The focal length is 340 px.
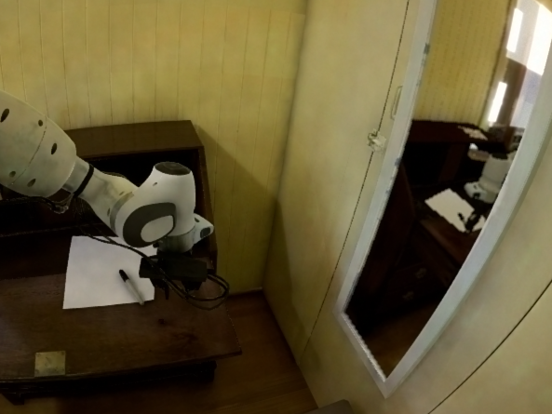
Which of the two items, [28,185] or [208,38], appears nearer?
[28,185]

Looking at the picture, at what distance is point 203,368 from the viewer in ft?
4.284

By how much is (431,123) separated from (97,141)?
3.226 ft

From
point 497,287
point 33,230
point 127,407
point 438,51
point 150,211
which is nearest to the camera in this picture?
point 150,211

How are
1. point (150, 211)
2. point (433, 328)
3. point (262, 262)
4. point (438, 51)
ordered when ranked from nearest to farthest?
point (150, 211) < point (438, 51) < point (433, 328) < point (262, 262)

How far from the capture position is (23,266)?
2.623 ft

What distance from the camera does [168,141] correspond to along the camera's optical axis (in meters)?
1.038

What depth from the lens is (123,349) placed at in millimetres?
677

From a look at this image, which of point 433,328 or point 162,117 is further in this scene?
point 162,117

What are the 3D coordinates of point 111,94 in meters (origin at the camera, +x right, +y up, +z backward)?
(-0.595, 0.424, -1.084)

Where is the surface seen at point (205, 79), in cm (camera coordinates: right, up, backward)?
(-26.2, 48.8, -119.6)

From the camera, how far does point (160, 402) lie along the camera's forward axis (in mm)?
1268

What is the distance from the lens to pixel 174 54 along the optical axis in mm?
1098

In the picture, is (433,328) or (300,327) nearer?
(433,328)

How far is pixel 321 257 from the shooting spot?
4.233 ft

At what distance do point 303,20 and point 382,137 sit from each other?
2.125 ft

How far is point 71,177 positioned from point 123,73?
74.0 cm

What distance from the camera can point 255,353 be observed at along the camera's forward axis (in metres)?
1.588

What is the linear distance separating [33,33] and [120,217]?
2.935ft

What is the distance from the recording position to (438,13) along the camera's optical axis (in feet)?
1.979

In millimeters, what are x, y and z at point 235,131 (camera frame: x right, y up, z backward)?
(-167, 315, -1367)

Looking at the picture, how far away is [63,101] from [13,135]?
2.994 ft

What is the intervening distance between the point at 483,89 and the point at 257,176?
1.102m
